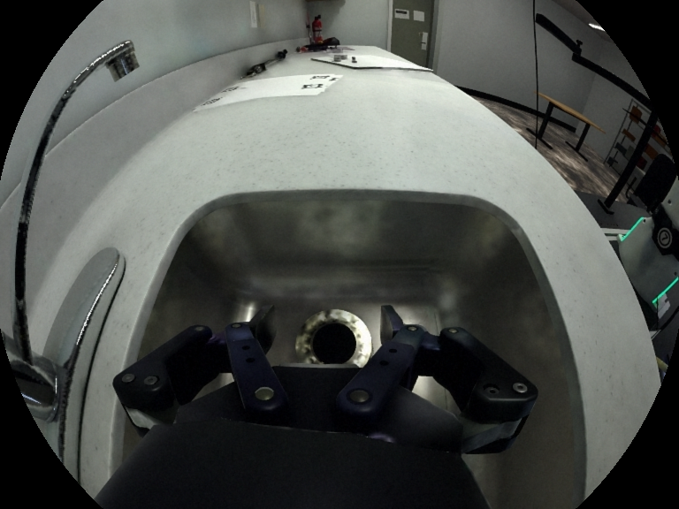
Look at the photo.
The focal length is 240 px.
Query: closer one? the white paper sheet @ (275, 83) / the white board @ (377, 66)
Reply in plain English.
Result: It's the white paper sheet.
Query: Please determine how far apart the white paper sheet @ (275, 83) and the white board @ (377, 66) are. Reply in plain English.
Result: ~32 cm
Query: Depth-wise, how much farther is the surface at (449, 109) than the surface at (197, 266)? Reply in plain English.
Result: I'd say 12 cm.
